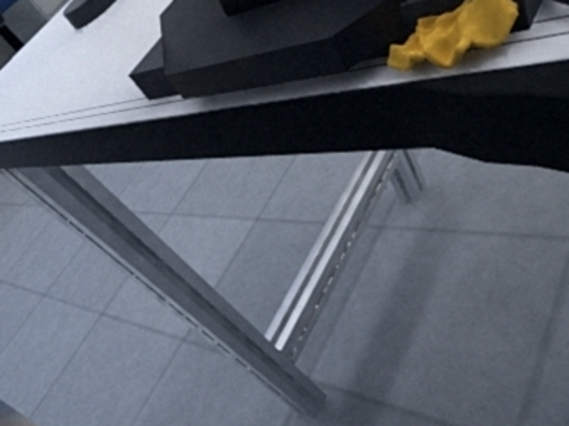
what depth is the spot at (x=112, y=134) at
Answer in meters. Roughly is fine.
0.21 m
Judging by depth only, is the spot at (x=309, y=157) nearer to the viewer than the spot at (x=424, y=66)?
no
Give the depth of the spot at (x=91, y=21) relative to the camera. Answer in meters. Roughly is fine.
0.36 m
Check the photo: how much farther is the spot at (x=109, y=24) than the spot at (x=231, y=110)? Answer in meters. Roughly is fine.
0.17 m
